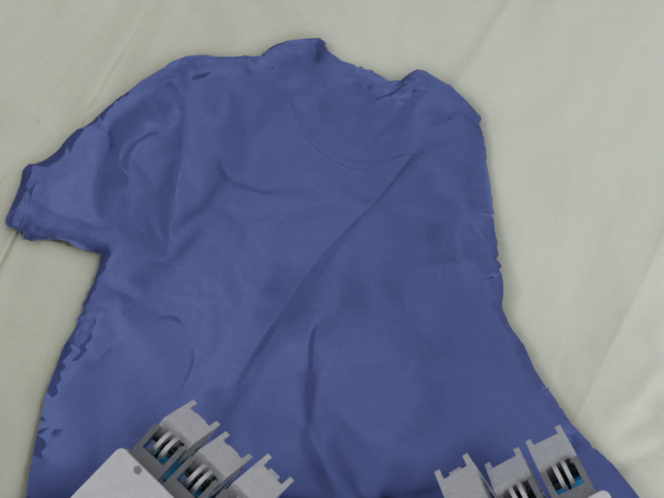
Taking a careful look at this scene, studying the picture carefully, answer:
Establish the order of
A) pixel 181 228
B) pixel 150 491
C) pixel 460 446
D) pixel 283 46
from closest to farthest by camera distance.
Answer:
pixel 150 491
pixel 460 446
pixel 181 228
pixel 283 46

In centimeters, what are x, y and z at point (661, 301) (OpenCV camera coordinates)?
(27.0, 4.3, 116.5)

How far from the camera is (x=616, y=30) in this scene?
1.29m

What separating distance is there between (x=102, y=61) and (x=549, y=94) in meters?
0.40

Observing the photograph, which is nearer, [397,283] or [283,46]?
[397,283]

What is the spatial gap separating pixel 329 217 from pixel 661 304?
0.28 metres

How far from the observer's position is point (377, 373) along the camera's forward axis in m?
1.12

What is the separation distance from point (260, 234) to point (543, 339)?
0.810ft

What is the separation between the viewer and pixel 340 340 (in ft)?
3.70

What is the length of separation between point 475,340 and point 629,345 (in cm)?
12.7

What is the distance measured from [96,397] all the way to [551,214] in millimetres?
406

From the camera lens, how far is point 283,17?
1297 mm

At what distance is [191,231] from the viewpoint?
1.18 meters

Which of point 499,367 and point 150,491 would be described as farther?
point 499,367

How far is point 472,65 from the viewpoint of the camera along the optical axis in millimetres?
1274

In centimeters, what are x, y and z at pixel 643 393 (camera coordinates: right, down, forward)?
(24.6, 11.5, 112.8)

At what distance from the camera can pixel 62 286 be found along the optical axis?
116.8 centimetres

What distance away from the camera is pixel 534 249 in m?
1.19

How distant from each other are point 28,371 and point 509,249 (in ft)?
1.33

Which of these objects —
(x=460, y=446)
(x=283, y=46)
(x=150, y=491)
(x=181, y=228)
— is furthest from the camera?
(x=283, y=46)

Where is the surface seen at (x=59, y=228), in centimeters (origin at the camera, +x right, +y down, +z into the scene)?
(-22.5, -1.7, 117.7)

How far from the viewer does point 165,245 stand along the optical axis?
46.24 inches

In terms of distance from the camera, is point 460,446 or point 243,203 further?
point 243,203
